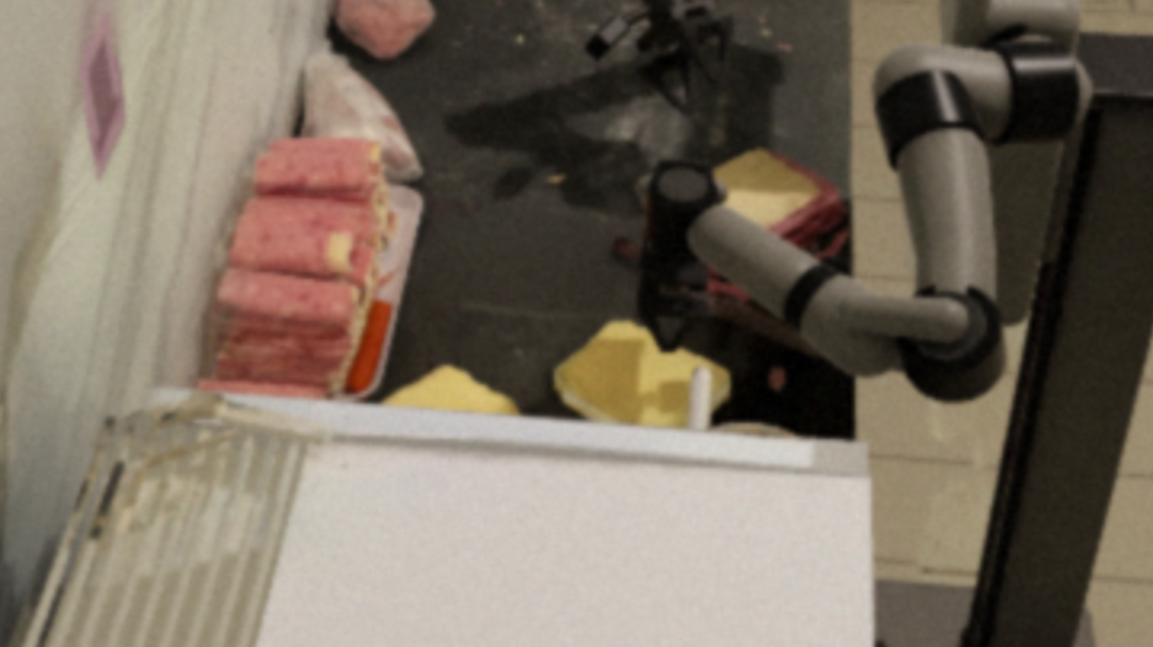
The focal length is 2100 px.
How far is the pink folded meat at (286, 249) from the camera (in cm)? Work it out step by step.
Actual size ≈ 11.8 cm
Edge pixels: (234, 246), (348, 254)
Apparent size = √((348 - 234)² + (254 - 246)²) = 114 px
Depth = focal length × actual size / apparent size = 2100 × 11.8 / 114 = 217.4 cm
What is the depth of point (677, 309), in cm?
204.9
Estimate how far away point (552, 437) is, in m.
1.606
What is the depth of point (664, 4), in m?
2.346
